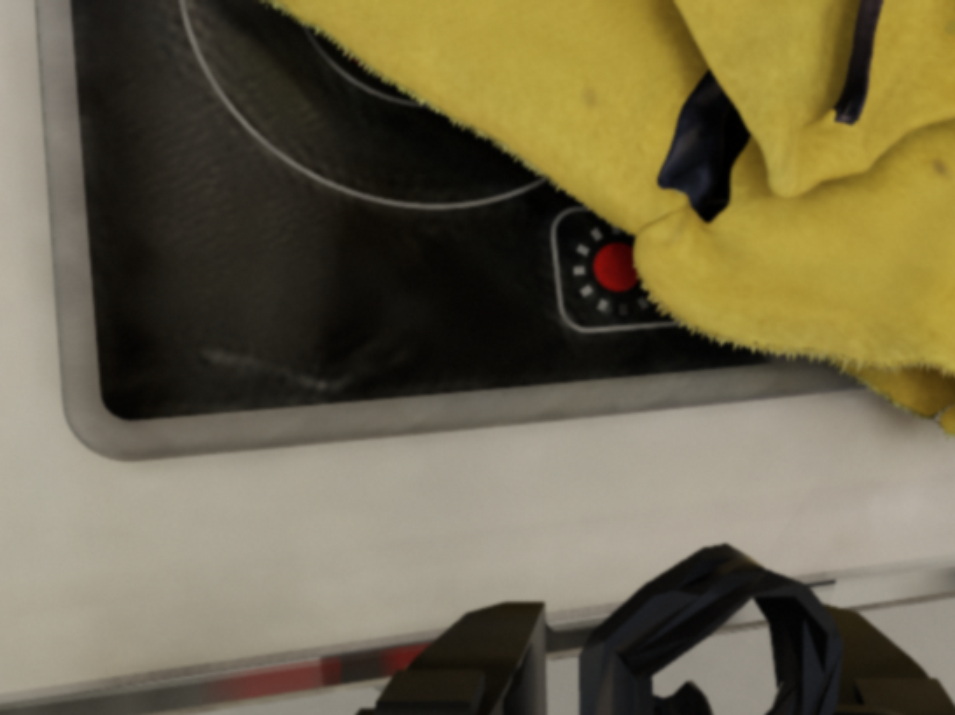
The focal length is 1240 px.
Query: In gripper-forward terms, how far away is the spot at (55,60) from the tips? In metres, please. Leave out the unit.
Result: 0.076
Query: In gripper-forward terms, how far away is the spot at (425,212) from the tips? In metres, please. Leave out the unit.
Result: 0.090
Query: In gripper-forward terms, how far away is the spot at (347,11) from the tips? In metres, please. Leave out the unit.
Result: 0.082
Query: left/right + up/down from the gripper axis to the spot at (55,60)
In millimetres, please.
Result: left 131 and up 108
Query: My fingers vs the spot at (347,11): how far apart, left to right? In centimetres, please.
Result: left 7.0
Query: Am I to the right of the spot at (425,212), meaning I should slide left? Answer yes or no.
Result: yes
